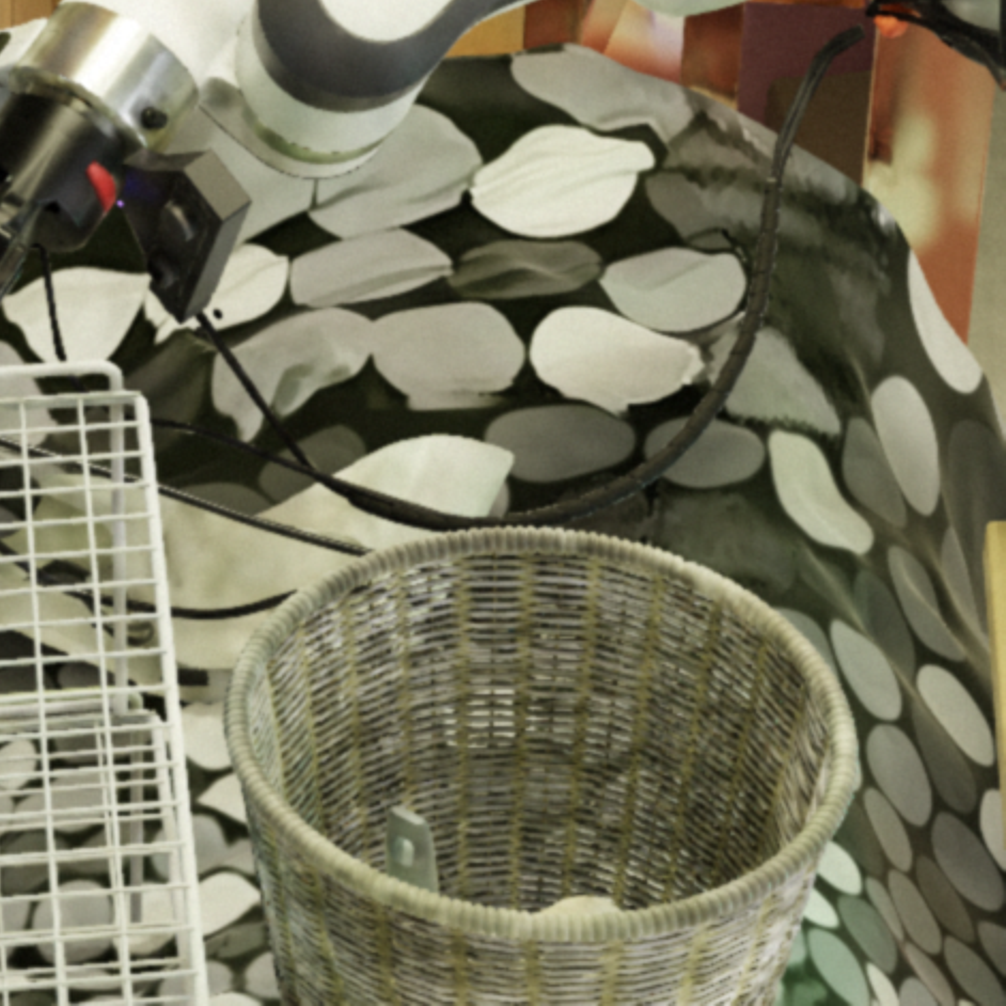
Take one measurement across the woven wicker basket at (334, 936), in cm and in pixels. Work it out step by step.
Physical span ≈ 27.9 cm
Opposite edges: (232, 765), (858, 765)
Apparent span = 858 - 232 = 626 px
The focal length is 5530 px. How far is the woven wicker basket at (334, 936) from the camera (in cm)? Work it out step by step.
Distance = focal length · physical span / apparent span = 5530 · 27.9 / 626 = 246.5 cm
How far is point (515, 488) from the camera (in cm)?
313.9
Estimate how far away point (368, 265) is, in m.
3.296
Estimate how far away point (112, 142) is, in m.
2.805
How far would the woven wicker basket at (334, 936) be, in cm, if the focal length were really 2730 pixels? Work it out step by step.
Distance = focal length · physical span / apparent span = 2730 · 27.9 / 626 = 121.7 cm
